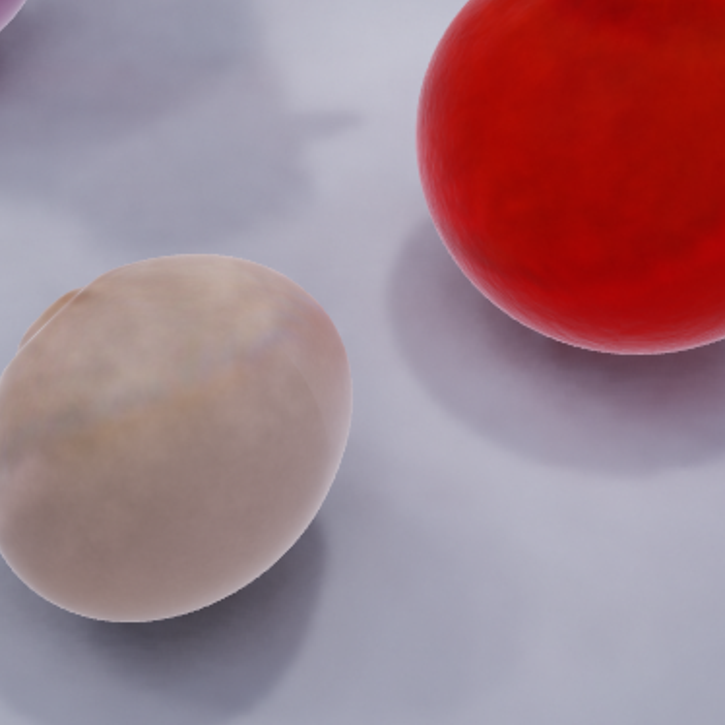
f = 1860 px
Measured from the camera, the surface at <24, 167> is 38.4 centimeters away.
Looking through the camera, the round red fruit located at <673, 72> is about 30.3 centimeters away.
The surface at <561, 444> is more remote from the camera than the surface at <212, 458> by 7.3 centimeters.
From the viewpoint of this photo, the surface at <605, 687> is 29.4 centimeters away.
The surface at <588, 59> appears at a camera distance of 30.7 centimeters.
